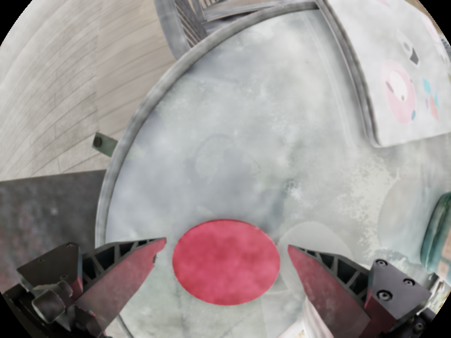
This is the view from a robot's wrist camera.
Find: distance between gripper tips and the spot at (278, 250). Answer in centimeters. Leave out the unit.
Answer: 4.5
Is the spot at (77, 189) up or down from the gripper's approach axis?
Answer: up
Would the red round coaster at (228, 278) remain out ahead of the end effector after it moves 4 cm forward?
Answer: No.
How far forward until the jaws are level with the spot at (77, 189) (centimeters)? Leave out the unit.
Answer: 7.0
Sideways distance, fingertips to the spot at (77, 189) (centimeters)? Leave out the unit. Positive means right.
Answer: -21.0
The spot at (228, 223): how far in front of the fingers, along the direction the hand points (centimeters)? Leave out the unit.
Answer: 1.6
